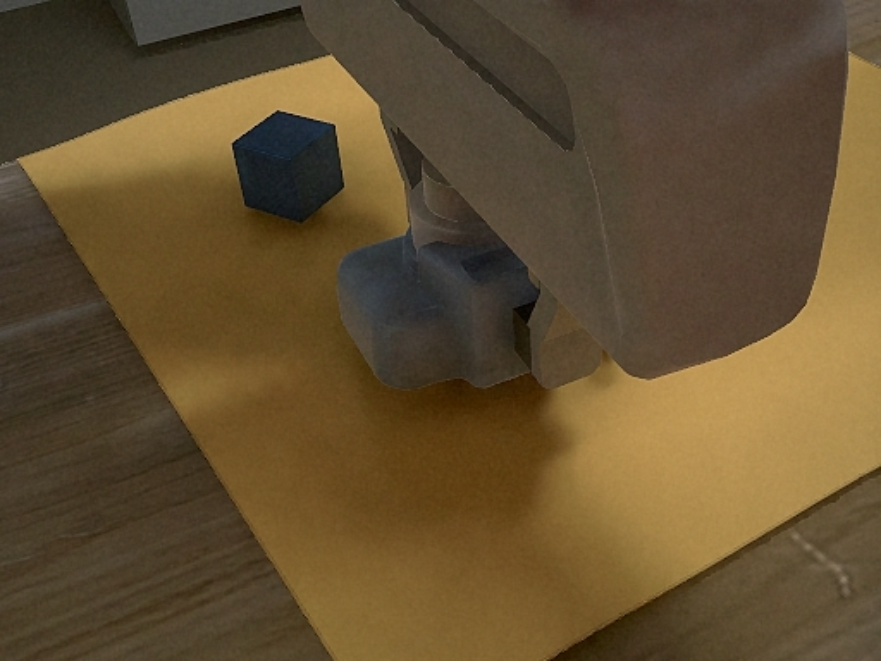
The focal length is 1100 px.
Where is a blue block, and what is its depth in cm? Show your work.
Position in the image: (288, 159)
Edge pixels: (239, 176), (340, 156)
Apparent size = sqrt((340 - 239)^2 + (176 - 156)^2) = 103 px
Real size: about 3.5 cm
Depth = focal length * real size / apparent size = 1100 * 3.5 / 103 = 37.4 cm
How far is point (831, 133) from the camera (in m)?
0.19
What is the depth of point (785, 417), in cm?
28.9
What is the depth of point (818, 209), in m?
0.19
